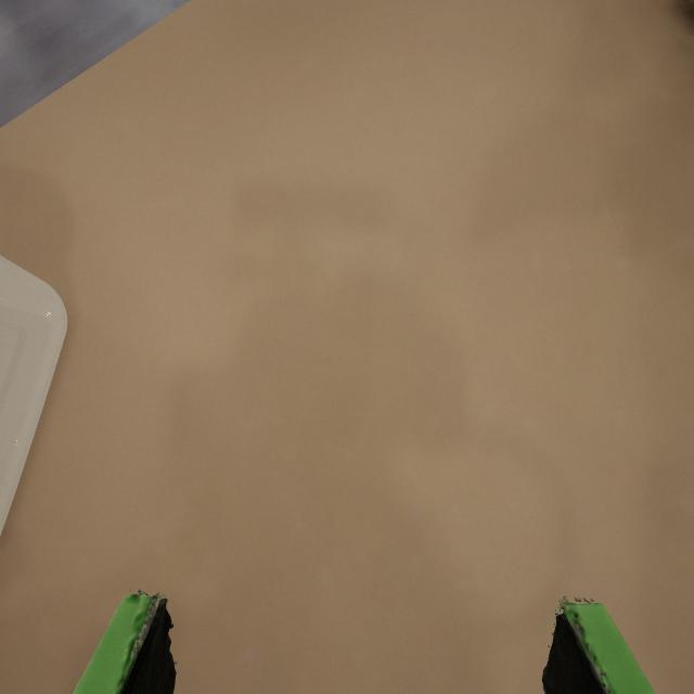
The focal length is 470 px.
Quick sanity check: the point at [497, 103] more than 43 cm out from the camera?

Nope.

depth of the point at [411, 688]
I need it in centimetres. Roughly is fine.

22

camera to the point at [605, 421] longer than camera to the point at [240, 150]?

Nope.

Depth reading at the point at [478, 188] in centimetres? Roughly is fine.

26

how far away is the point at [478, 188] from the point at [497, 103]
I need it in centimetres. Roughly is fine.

5

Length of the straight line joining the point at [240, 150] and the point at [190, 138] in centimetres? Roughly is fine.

3

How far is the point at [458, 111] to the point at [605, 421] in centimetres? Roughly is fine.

19

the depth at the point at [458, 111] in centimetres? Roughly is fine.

27

